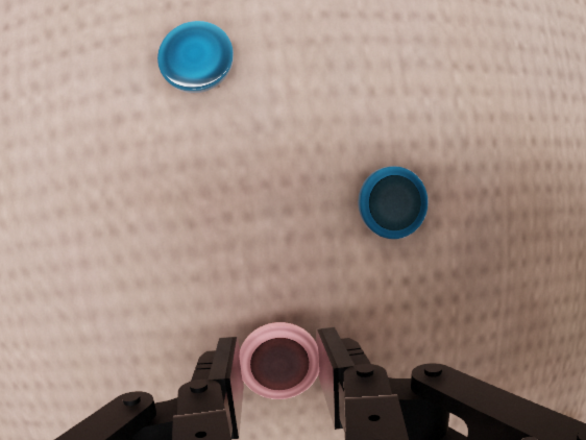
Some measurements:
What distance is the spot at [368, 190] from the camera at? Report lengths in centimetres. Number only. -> 15.8
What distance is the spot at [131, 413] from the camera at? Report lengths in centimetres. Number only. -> 9.0
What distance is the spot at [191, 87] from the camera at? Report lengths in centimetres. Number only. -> 14.8
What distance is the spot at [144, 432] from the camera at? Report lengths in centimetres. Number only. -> 9.2
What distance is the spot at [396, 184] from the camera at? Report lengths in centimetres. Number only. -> 15.8
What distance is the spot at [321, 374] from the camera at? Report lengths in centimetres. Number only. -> 14.1
